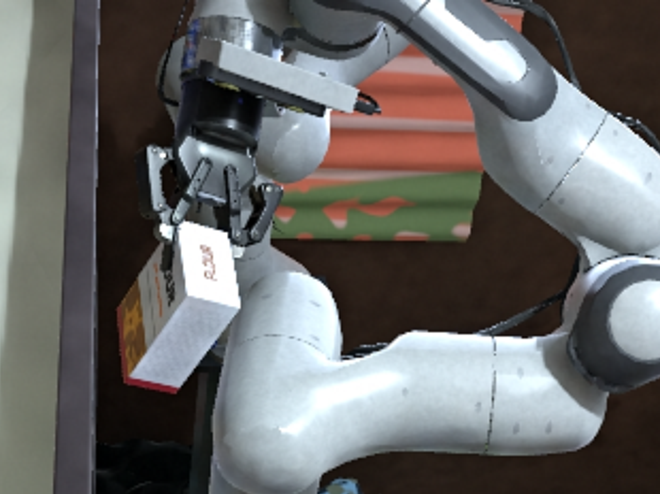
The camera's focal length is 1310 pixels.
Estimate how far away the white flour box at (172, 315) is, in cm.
116.4
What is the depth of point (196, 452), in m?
1.965
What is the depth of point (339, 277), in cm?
221.9
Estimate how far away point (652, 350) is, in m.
1.098
